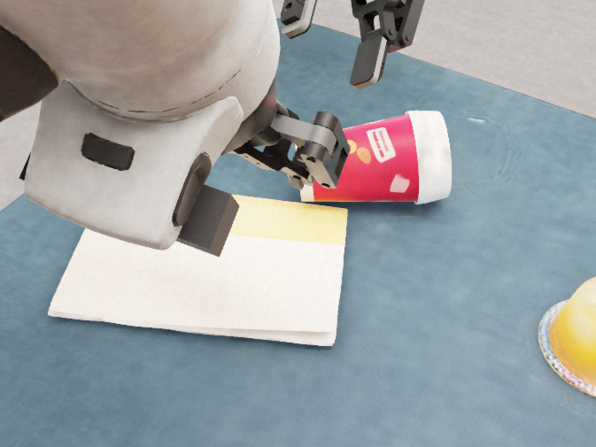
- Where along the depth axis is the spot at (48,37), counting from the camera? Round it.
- 22 centimeters
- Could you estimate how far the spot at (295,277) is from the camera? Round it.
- 58 centimeters
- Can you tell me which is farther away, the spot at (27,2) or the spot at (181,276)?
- the spot at (181,276)
